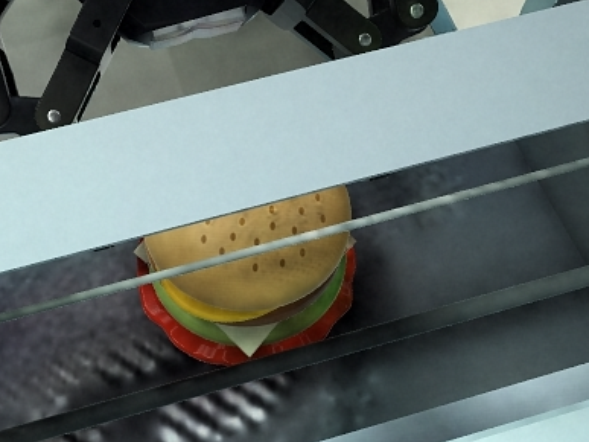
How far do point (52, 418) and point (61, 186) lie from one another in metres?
0.129

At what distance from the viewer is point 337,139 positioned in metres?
0.141

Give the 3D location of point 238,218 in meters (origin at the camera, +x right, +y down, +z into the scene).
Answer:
(-0.017, -0.001, 0.227)

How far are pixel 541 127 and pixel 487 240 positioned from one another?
16.1cm

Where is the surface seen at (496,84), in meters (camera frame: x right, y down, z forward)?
(0.038, -0.026, 0.150)

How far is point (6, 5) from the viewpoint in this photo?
0.779 ft

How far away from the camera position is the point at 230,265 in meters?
0.223

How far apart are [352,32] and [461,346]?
118 mm

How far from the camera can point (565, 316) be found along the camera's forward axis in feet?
0.940

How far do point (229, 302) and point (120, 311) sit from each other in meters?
0.069

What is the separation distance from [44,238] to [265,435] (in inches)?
5.96

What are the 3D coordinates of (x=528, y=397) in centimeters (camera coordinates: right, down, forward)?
(3.6, 2.7, 11.8)

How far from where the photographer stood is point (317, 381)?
0.268 m

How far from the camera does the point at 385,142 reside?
142 millimetres

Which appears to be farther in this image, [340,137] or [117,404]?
[117,404]

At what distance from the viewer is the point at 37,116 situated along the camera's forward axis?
0.223 meters

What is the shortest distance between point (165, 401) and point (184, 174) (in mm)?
128

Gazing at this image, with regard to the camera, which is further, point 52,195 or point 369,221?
point 369,221

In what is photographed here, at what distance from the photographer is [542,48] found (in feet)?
0.508

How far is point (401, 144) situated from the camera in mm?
141
